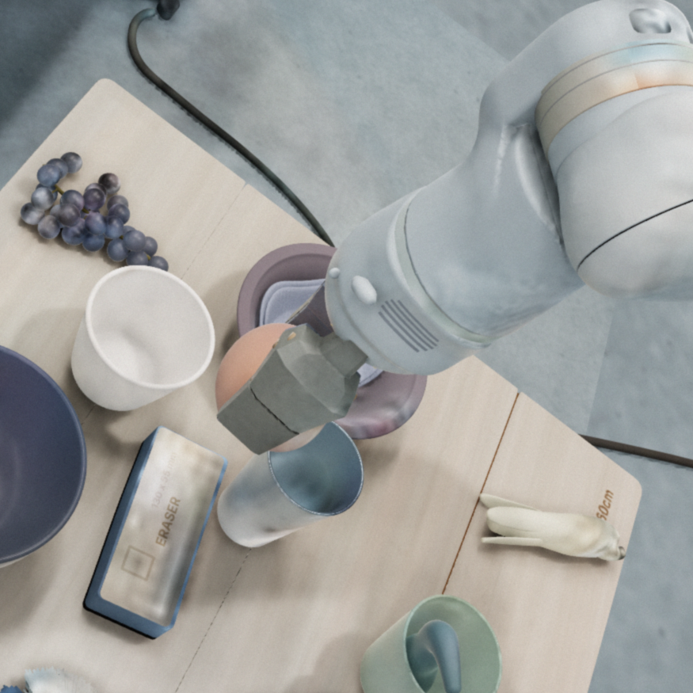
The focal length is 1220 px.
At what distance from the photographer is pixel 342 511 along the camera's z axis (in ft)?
2.580

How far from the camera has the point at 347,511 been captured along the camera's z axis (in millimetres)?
919

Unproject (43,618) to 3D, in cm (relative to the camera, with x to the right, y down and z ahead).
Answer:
(-19.0, 17.2, 76.3)

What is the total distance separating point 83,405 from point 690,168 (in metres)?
0.498

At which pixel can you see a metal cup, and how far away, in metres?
(255, 498), 0.800 metres

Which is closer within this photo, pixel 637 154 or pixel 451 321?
pixel 637 154

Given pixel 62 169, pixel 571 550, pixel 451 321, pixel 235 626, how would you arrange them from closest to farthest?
1. pixel 451 321
2. pixel 235 626
3. pixel 62 169
4. pixel 571 550

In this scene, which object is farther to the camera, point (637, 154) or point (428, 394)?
point (428, 394)

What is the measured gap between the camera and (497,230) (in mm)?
538

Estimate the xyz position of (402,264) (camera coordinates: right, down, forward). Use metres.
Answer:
(0.026, -0.039, 0.580)

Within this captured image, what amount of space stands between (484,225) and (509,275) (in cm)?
2.5

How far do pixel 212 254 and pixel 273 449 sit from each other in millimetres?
287

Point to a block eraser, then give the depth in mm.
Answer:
[150,505], 801 mm

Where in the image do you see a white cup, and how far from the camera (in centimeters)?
(158, 348), 87.9 centimeters

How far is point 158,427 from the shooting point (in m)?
0.831

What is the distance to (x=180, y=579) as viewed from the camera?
0.789 m

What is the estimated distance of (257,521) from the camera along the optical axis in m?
0.815

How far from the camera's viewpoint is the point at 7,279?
0.855 metres

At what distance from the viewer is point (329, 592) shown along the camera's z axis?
880mm

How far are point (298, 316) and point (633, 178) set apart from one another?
0.938ft
